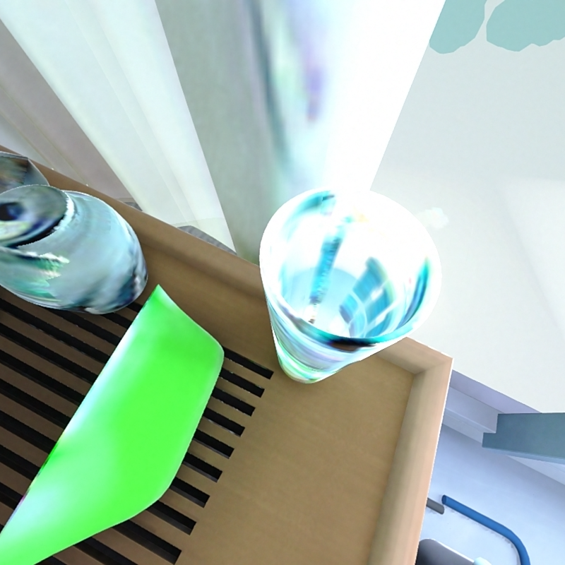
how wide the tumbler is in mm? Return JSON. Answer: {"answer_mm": 43}
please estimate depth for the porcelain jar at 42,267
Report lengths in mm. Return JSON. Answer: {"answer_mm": 107}
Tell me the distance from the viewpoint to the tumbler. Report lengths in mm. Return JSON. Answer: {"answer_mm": 90}
